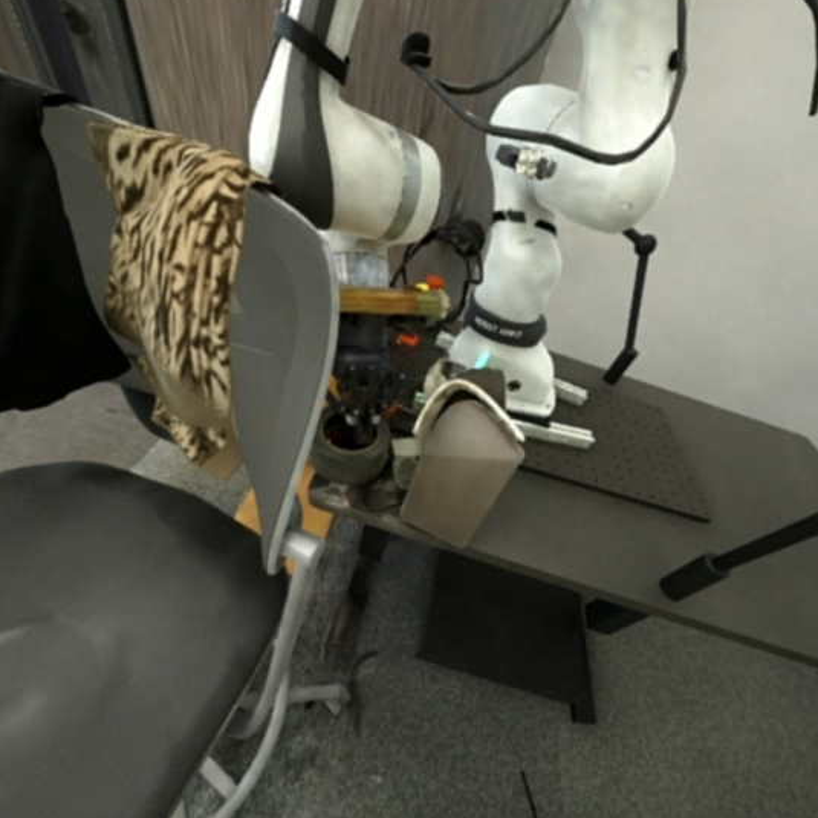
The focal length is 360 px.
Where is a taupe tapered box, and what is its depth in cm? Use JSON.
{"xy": [445, 503], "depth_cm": 42.0}
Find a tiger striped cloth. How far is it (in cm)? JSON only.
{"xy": [173, 182], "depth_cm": 24.0}
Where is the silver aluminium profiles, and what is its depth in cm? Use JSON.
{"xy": [569, 438], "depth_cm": 63.4}
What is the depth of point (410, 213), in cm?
34.7
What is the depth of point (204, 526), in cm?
49.9
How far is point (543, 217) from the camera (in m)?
0.500
